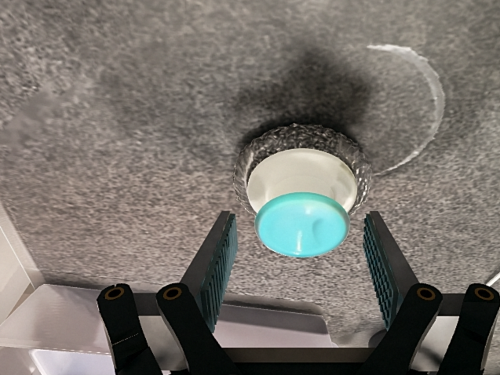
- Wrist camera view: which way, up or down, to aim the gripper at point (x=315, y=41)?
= up
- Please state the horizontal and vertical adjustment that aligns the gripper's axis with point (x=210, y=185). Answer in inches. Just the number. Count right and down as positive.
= -2.4, -0.1
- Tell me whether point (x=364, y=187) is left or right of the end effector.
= right
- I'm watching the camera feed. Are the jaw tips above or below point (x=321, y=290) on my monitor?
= above
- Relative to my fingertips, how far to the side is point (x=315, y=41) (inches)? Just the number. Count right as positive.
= 0.3
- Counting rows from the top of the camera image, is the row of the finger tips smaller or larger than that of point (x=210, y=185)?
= larger
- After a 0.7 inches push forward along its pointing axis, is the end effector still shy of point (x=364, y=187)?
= yes
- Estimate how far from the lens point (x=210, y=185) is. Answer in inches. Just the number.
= 9.4
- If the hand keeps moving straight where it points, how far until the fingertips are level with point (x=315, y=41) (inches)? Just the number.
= 0.6
